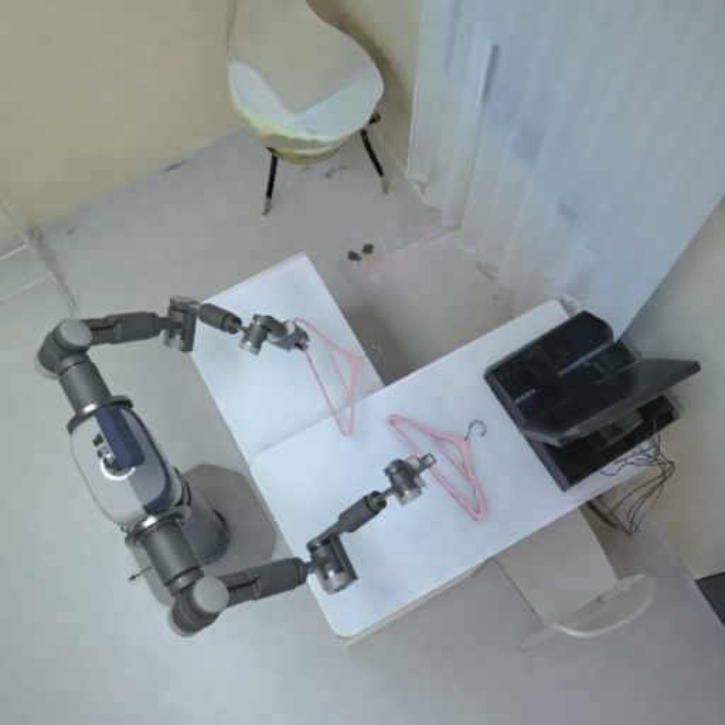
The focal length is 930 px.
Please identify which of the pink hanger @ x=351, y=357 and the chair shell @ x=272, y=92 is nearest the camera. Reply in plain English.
The pink hanger is closer.
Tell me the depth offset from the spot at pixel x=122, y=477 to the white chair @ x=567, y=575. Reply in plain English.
Depth difference is 0.76 meters.
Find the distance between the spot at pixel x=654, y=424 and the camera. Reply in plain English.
Roughly 2.72 meters.
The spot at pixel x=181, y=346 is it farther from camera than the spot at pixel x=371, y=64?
no
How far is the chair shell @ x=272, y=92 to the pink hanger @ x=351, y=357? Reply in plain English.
Just about 1.10 meters.
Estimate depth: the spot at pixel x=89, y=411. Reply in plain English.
Around 2.32 meters.
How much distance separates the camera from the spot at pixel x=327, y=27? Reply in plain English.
The depth is 3.38 meters.
